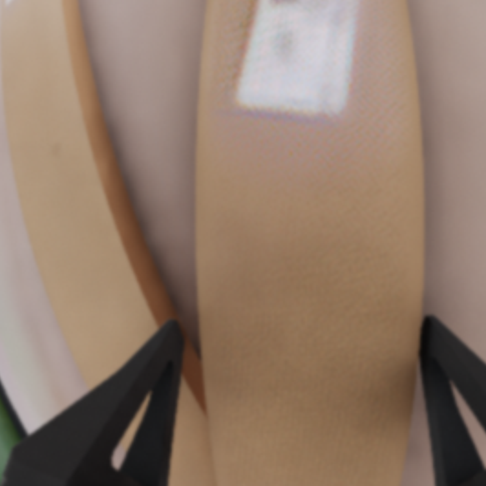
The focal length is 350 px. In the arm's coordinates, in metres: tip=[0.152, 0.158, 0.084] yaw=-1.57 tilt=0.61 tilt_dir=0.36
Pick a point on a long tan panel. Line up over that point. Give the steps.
Long tan panel: pixel (291, 136)
Where the gripper would land: (309, 318)
Gap right in the image ≈ -0.004 m
Gap up in the image ≈ 0.069 m
Image right, in the arm's axes = (cos(yaw), sin(yaw)) = (cos(-1.57), sin(-1.57)) = (0.001, -1.000)
Image up, in the arm's axes = (-sin(yaw), cos(yaw)) = (1.000, 0.001)
Move = gap right × image right + gap up × image up = -0.004 × (0.001, -1.000) + 0.069 × (1.000, 0.001) = (0.069, 0.004) m
New position = tip + move = (0.152, 0.158) + (0.069, 0.004) = (0.221, 0.162) m
Length of the move = √(0.069² + 0.004²) = 0.069 m
Lined up before moving (within 0.02 m)? 0.069 ≥ 0.02, so no
